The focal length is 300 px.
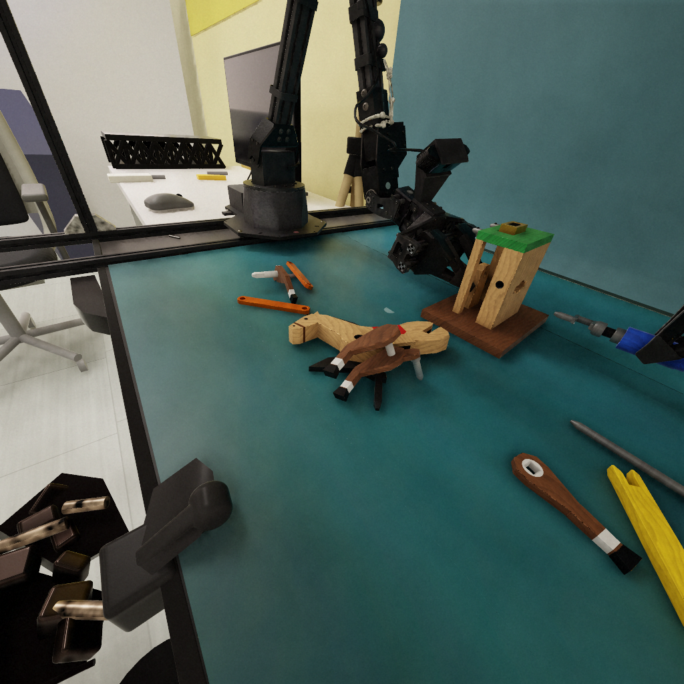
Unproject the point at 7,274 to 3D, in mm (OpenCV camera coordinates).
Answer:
(-474, -95, 424)

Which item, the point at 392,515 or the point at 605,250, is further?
the point at 605,250

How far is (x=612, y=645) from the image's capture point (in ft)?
0.514

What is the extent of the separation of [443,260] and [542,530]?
1.019 feet

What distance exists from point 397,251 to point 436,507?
330 millimetres

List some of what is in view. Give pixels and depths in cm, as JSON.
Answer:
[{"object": "rod", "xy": [640, 463], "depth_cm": 23.9}, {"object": "pole", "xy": [650, 528], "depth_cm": 19.8}, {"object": "crank", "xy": [631, 345], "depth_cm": 29.1}, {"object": "link", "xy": [295, 306], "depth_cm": 40.8}, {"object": "hind legs", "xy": [381, 340], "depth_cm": 27.7}, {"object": "foreleg", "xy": [554, 486], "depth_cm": 21.9}]

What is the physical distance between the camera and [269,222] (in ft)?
1.948

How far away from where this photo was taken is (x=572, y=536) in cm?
19.9

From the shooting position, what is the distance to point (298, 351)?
1.114 ft

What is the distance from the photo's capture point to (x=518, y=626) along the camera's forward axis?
16.0cm

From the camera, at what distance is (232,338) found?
352mm

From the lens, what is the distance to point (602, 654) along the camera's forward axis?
15.4 centimetres

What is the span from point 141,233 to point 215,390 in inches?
20.84

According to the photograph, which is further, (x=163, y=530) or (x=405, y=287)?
(x=405, y=287)

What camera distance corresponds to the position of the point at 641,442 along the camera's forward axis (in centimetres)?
26.7

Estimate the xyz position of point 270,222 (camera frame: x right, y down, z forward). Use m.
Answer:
(-0.141, -0.238, 0.592)

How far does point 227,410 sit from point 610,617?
0.935 feet
